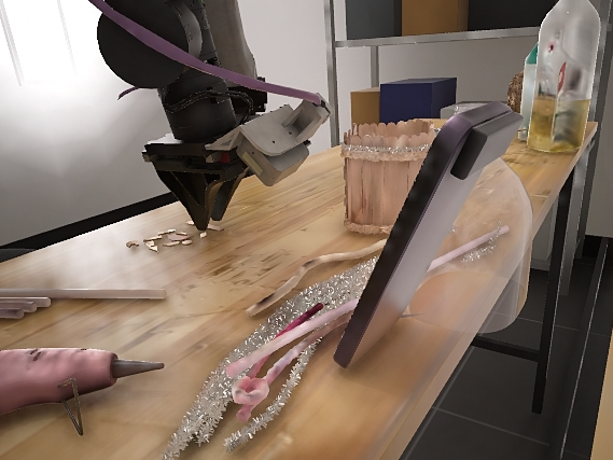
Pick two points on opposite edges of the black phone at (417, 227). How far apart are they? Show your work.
True size ~ 14.9 cm
Edges: (334, 359), (497, 101)
Size in pixels = sqrt((497 - 334)**2 + (359 - 101)**2) = 305 px
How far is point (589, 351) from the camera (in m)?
1.542
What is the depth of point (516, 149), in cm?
81.9
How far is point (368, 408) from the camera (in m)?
0.243
